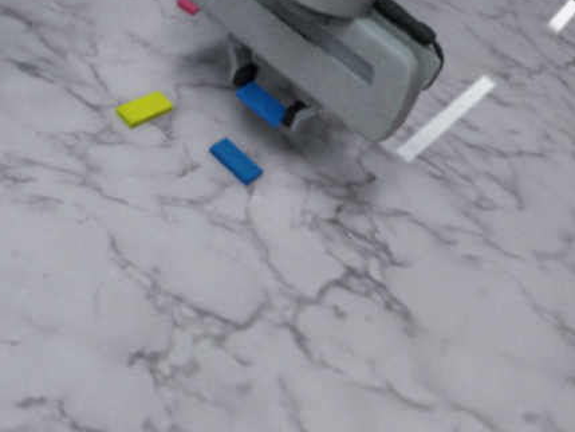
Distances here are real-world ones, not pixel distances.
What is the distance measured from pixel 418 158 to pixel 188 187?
0.781 feet

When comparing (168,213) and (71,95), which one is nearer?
(168,213)

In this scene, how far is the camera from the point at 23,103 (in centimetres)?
50.4

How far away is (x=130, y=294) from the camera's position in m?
0.443

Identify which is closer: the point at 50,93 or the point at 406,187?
the point at 50,93

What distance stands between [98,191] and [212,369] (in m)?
0.153

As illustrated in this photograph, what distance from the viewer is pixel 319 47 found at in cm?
45.3

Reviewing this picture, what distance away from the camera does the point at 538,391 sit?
1.694ft

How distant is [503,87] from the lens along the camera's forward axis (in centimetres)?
77.1

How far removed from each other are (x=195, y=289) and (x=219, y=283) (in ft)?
0.060

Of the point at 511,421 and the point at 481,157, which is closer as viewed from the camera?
the point at 511,421

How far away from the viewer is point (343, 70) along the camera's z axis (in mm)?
449

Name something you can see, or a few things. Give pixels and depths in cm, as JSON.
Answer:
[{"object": "blue block", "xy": [255, 101], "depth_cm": 52.1}, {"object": "yellow block", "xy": [138, 109], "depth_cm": 53.2}]

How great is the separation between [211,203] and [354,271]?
0.123 meters

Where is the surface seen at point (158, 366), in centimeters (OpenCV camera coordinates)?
(-7.9, 9.3, 42.0)

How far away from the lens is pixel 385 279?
20.79 inches

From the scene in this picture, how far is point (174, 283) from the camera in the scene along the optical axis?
0.459 metres

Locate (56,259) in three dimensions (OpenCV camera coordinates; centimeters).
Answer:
(-14.8, 2.8, 43.9)
